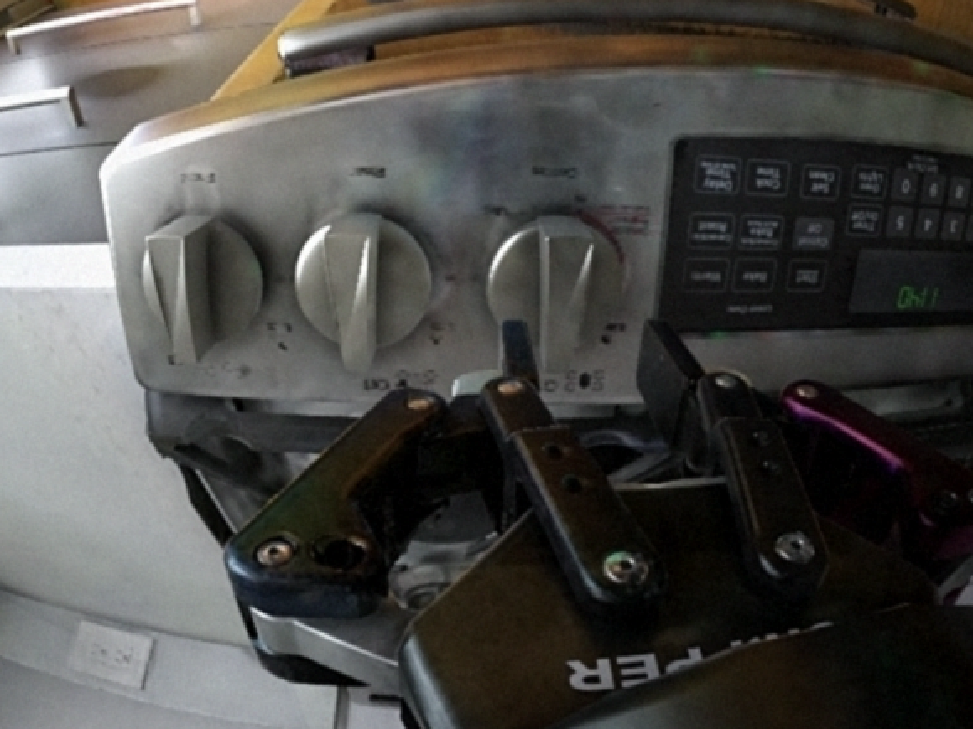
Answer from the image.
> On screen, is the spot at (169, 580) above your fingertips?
No.
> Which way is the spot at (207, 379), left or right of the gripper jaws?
I'd say left.
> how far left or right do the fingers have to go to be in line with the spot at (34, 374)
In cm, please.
It comes to 29.9 cm to the left.
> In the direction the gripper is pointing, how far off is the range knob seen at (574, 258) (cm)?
Around 3.3 cm to go.
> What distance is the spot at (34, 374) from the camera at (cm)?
The depth is 31.4 cm.
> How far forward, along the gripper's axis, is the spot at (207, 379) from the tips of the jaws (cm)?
6.9 cm in the pointing direction.
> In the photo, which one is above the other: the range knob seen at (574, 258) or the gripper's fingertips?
In the photo, the range knob seen at (574, 258) is above the gripper's fingertips.
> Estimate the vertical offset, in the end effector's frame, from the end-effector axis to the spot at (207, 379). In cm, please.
Shift 5.0 cm down.
